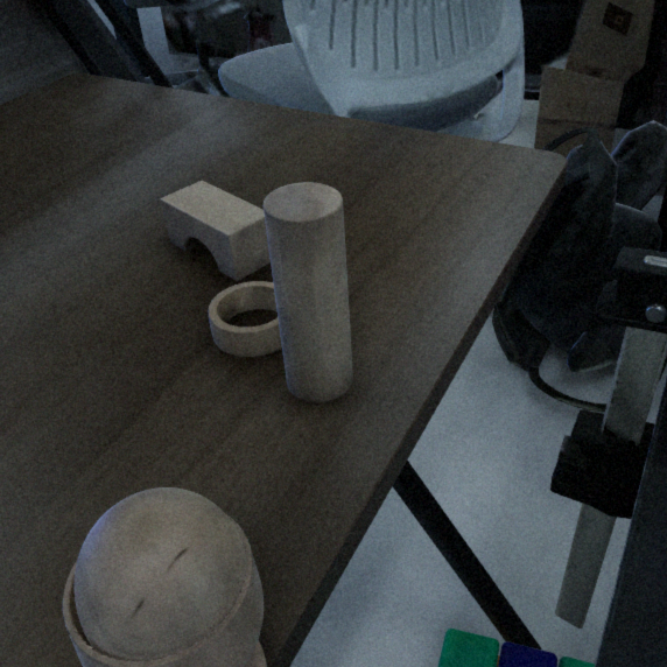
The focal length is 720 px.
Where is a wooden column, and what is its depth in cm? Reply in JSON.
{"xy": [308, 212], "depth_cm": 25.7}
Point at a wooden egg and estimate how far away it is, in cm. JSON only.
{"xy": [181, 589], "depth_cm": 16.2}
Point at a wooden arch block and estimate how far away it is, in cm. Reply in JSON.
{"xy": [201, 217], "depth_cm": 37.9}
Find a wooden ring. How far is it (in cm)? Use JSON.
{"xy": [229, 339], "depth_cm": 32.8}
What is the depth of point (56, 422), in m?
0.304
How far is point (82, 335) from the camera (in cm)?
35.0
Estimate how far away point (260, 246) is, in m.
0.384
